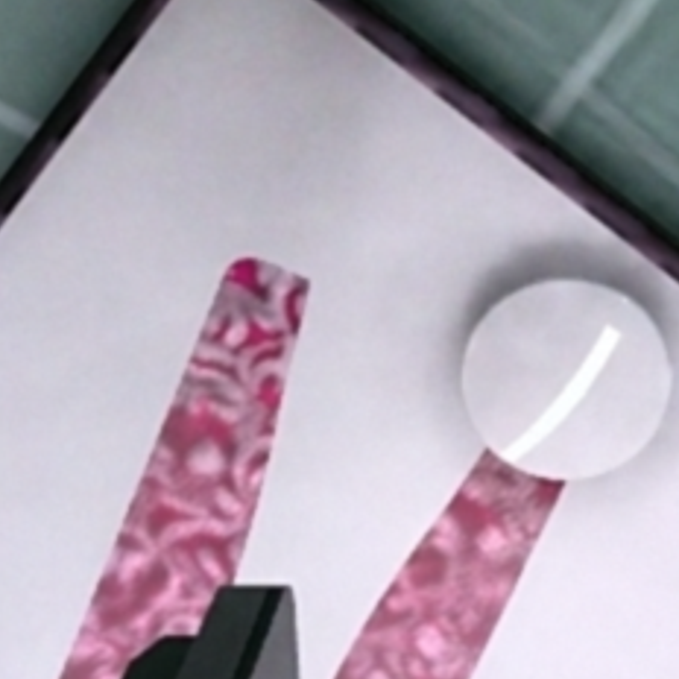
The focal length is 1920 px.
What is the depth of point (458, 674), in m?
0.288
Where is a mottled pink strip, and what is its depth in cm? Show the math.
Position in the image: (200, 510)
Opposite edges: (135, 492), (248, 538)
Apparent size = √((248 - 135)² + (538 - 492)²) = 122 px
Real size ≈ 1.8 cm
Distance = focal length × real size / apparent size = 1920 × 1.8 / 122 = 28.3 cm
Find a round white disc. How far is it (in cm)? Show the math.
Position in the image: (554, 373)
Opposite edges: (459, 377), (673, 377)
Apparent size = 673 - 459 = 214 px
Real size ≈ 2.9 cm
Distance = focal length × real size / apparent size = 1920 × 2.9 / 214 = 26.0 cm
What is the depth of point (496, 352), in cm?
26.0
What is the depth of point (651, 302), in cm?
27.0
